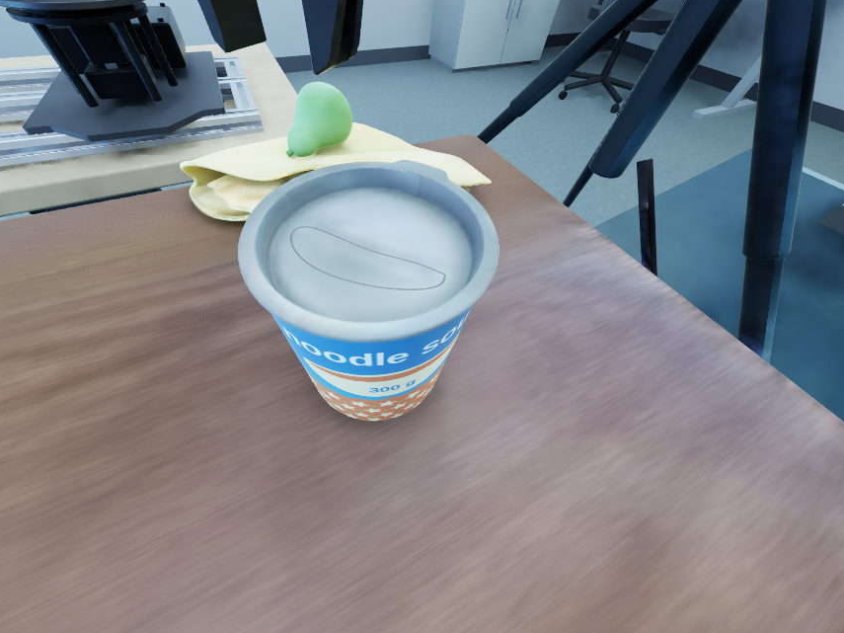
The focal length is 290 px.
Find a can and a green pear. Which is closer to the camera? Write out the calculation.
Can: pixel (378, 249), depth: about 8.3 cm
Green pear: pixel (329, 108), depth: about 19.5 cm
Compare the depths: 8.3 < 19.5
Closer: can
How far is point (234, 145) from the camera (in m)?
0.298
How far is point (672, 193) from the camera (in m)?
0.297
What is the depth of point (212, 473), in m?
0.109
